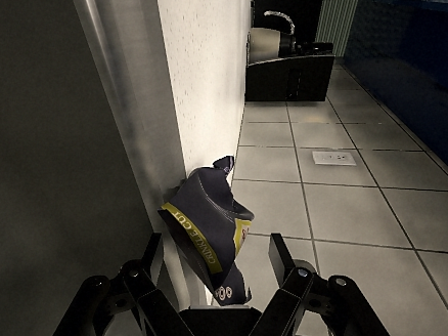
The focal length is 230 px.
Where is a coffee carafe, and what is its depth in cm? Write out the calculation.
Pixel: (268, 48)
Endpoints: (249, 37), (295, 37)
Size in pixels = 295 - 249 = 46 px
Real size ≈ 20.1 cm
Distance from the camera = focal length * real size / size in pixels = 230 * 20.1 / 46 = 100.5 cm
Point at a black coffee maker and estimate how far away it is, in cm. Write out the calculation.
Pixel: (312, 75)
Endpoints: (245, 66), (331, 70)
Size in pixels = sqrt((331 - 245)^2 + (70 - 66)^2) = 86 px
Real size ≈ 35.6 cm
Distance from the camera = focal length * real size / size in pixels = 230 * 35.6 / 86 = 95.2 cm
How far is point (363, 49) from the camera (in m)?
1.29
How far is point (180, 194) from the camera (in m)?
0.16
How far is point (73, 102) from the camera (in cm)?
11.4
